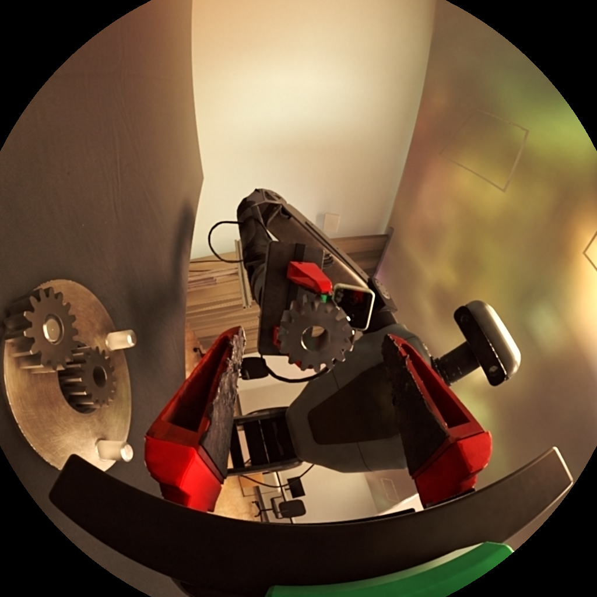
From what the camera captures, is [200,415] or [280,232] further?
[280,232]

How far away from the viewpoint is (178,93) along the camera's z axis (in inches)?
14.98

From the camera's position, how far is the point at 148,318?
25.3 cm

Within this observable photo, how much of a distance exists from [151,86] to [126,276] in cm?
35.2

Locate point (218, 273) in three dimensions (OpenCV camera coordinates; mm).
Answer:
(-418, -133, 1150)

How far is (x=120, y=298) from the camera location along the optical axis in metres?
0.190

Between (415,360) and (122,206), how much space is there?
0.310m

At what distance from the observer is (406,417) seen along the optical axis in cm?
6.8

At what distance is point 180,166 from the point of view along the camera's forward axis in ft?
1.557

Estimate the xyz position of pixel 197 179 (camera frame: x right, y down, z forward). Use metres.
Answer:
(-0.378, -0.444, 0.722)

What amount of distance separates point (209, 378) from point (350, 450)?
463mm

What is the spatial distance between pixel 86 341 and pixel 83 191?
12.9 cm

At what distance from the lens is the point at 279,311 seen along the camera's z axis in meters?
0.209

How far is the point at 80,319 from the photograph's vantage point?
11.2 centimetres

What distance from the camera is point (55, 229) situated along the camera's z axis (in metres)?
0.092

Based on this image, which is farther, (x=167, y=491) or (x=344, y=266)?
(x=344, y=266)

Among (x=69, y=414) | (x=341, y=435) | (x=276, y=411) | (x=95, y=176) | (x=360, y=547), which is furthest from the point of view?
(x=276, y=411)
